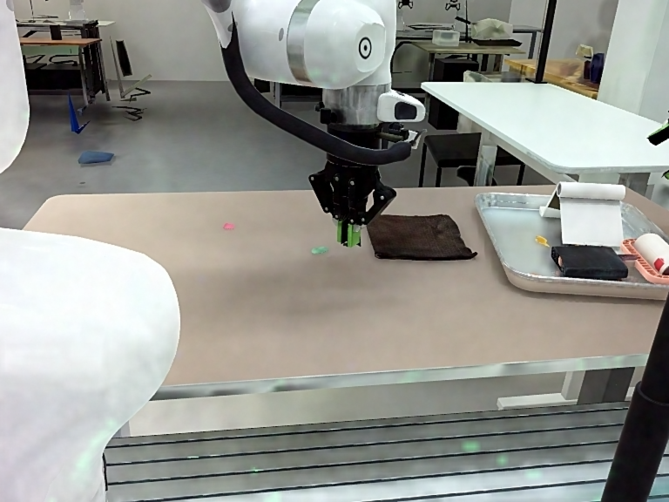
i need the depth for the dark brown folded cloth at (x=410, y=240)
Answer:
It's roughly 93.9 cm from the lens.
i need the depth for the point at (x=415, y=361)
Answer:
It's roughly 66.0 cm from the lens.
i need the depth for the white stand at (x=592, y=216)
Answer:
It's roughly 97.1 cm from the lens.
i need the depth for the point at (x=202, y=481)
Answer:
It's roughly 67.5 cm from the lens.
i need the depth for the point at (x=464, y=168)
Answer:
It's roughly 266.4 cm from the lens.
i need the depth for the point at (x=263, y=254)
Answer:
It's roughly 89.4 cm from the lens.
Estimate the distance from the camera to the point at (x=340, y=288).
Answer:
80.8 cm or so.
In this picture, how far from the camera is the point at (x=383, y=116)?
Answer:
71.6 cm or so.
